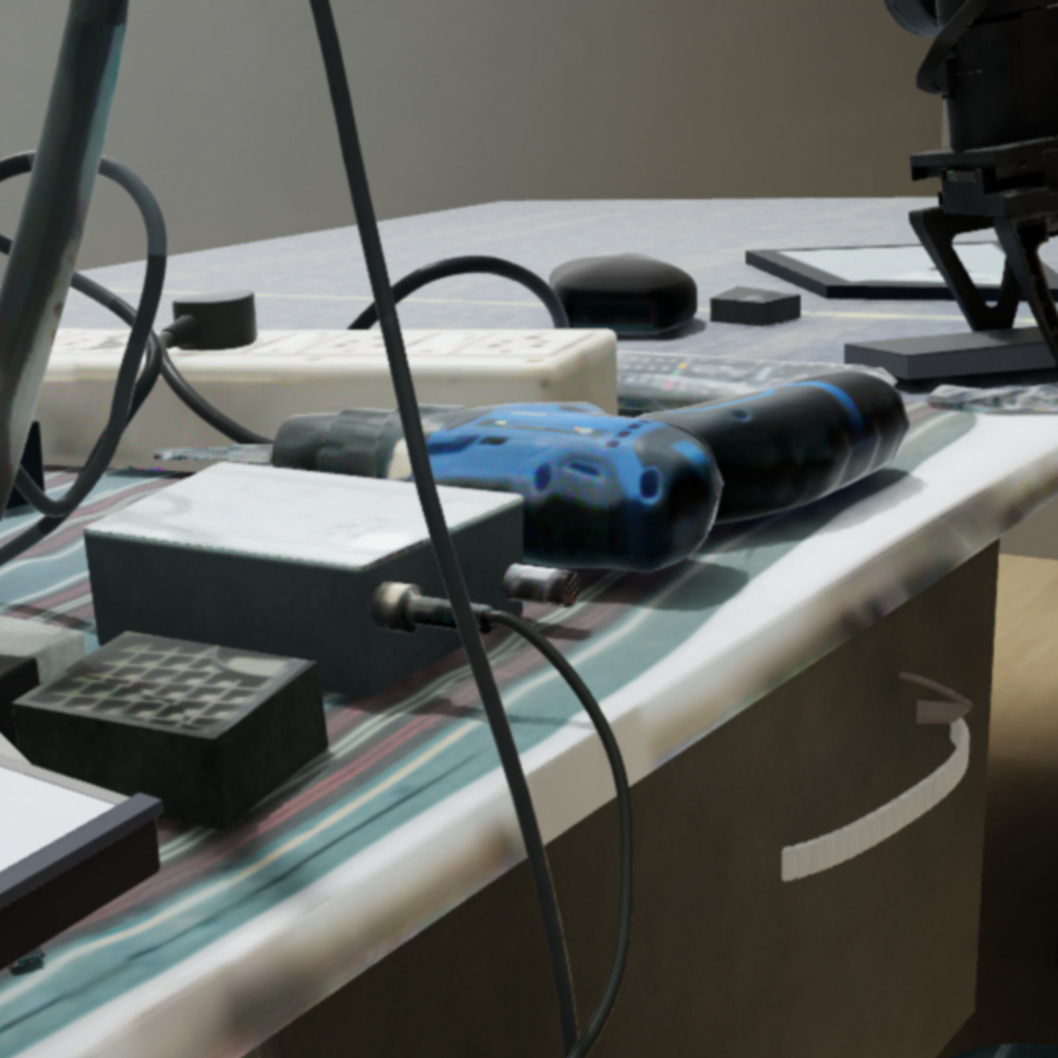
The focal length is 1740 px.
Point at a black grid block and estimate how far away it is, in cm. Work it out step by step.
Position in the image: (134, 688)
Opposite edges: (12, 704), (318, 754)
Span in the image = sqrt((318 - 12)^2 + (754 - 704)^2) = 310 px
Physical span ≈ 7.2 cm
Depth = focal length * physical span / span in the image = 1740 * 7.2 / 310 = 40.4 cm
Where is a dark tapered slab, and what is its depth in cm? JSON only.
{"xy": [959, 360], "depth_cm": 80.1}
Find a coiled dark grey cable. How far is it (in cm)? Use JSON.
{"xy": [127, 407], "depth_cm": 49.9}
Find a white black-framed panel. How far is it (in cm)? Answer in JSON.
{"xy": [864, 264], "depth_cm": 120.1}
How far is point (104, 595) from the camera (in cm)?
50.0
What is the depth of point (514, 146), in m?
2.151
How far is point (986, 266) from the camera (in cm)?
115.4
